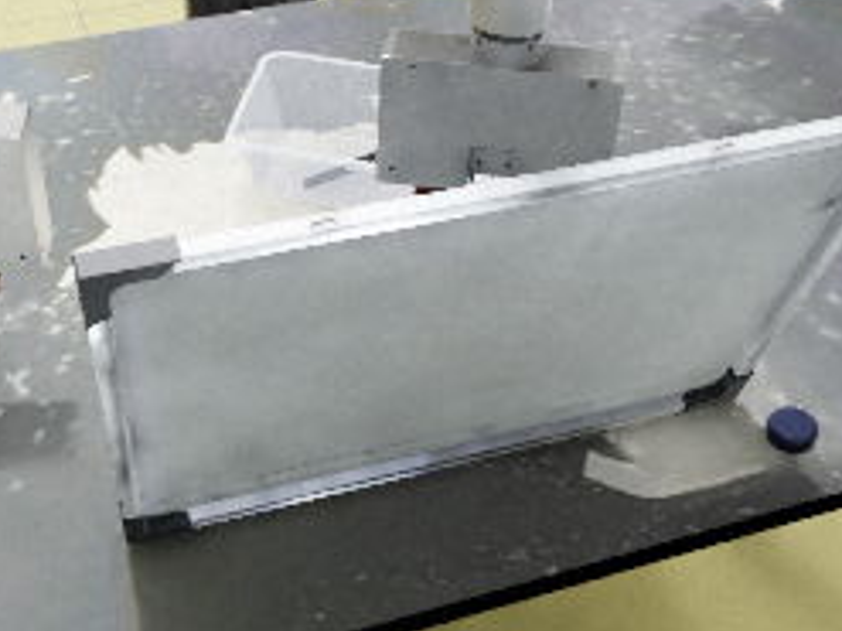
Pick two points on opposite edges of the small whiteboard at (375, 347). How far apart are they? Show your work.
Physical size: about 39.7 cm
Edges: (102, 399), (831, 262)
Apparent size = sqrt((831 - 102)^2 + (399 - 262)^2) = 742 px
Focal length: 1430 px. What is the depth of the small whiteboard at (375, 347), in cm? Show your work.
Depth = focal length * physical size / apparent size = 1430 * 39.7 / 742 = 76.5 cm
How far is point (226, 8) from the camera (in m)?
1.64
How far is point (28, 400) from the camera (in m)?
0.91
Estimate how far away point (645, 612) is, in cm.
173.4
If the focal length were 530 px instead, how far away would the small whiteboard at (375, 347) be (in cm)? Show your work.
Depth = focal length * physical size / apparent size = 530 * 39.7 / 742 = 28.4 cm
